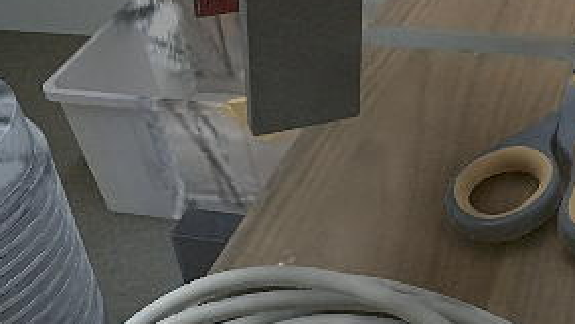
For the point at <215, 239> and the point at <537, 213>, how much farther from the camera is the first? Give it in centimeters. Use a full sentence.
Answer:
The depth of the point at <215, 239> exceeds that of the point at <537, 213> by 122.1 centimetres.
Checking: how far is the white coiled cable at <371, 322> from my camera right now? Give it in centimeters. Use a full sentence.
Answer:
The depth of the white coiled cable at <371, 322> is 25.5 centimetres.
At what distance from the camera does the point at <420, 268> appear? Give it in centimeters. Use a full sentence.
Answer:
Along the camera's viewing axis, the point at <420, 268> is 37.5 centimetres out.
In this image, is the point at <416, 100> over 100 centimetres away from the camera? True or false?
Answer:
false
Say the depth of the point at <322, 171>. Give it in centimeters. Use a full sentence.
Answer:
The estimated depth of the point at <322, 171> from the camera is 43.3 centimetres.
